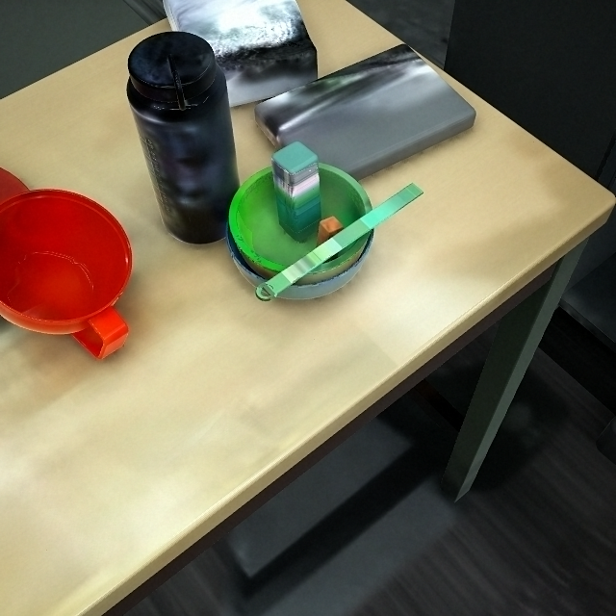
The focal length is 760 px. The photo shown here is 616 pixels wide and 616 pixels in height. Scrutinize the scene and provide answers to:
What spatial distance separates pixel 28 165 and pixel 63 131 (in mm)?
62

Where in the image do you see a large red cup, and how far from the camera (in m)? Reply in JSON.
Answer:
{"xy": [62, 293], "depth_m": 0.766}

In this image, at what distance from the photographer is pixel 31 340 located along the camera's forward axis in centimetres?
75.2

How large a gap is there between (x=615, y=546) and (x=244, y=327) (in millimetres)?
1212

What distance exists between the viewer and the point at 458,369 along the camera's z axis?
1.839m

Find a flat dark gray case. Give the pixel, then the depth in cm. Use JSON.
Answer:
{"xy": [372, 93], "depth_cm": 89.5}

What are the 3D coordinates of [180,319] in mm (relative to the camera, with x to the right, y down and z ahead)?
(-128, 11, 763)

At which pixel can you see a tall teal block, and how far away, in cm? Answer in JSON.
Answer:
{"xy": [293, 158], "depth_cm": 73.0}

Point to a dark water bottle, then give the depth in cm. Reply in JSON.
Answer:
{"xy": [196, 141], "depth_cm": 68.5}

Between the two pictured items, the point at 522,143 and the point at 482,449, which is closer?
the point at 522,143

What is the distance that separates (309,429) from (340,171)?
0.884 ft

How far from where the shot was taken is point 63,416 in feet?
2.318

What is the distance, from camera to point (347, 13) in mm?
1021

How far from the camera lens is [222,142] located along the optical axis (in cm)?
71.0

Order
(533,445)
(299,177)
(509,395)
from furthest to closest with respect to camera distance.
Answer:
(533,445)
(509,395)
(299,177)

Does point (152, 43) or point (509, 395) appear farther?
point (509, 395)

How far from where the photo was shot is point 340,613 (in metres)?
1.543

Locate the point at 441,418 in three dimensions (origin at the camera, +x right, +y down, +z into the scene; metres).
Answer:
(0.254, 0.210, 1.447)

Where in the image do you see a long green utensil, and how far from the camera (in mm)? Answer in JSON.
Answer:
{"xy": [346, 233], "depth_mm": 732}

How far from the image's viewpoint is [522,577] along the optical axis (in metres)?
1.576

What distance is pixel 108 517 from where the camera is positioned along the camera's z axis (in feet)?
2.147

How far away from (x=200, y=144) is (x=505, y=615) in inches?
49.20
